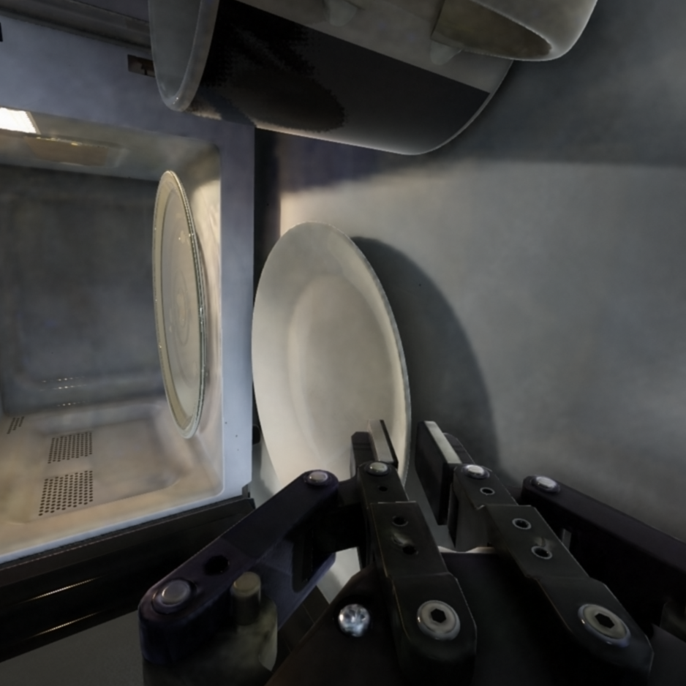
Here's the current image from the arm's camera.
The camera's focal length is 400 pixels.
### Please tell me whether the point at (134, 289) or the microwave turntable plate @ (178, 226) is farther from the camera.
point at (134, 289)

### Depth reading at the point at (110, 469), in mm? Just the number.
393

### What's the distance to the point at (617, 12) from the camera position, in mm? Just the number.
107

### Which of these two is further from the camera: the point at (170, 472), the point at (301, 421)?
point at (170, 472)

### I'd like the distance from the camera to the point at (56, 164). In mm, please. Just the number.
393

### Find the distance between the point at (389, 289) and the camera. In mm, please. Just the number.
198

